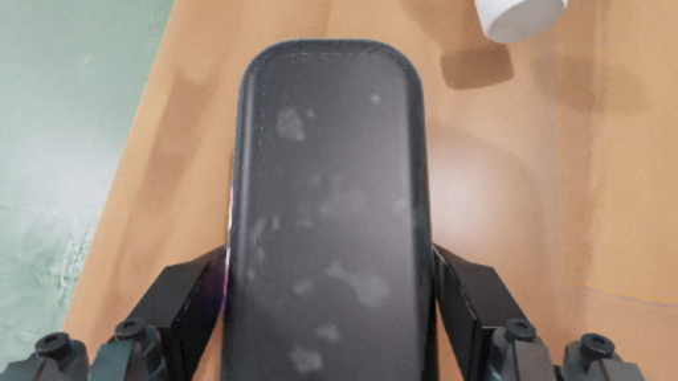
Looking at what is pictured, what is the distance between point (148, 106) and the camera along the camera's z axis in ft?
0.62

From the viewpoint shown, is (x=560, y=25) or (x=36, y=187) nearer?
(x=560, y=25)

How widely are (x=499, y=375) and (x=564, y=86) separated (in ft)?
0.50

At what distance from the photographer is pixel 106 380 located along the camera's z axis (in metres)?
0.07

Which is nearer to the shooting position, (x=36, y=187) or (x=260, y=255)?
(x=260, y=255)

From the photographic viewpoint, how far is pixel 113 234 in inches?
6.90

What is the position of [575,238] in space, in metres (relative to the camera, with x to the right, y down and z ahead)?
(0.094, 0.019, 0.175)

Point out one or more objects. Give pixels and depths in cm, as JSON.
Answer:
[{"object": "black glasses case", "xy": [351, 238], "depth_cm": 12.7}]

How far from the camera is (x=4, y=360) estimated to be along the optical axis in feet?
2.76

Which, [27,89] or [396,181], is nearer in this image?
[396,181]

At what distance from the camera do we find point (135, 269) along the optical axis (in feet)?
0.56

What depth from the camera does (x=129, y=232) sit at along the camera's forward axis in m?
0.18

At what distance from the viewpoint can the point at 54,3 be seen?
3.473ft

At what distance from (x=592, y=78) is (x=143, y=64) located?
40.22 inches

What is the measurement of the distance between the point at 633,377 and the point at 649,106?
0.17m

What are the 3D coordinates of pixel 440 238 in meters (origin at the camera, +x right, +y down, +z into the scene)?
(0.040, 0.019, 0.175)

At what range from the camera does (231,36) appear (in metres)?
0.20

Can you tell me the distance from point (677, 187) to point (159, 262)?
21.1cm
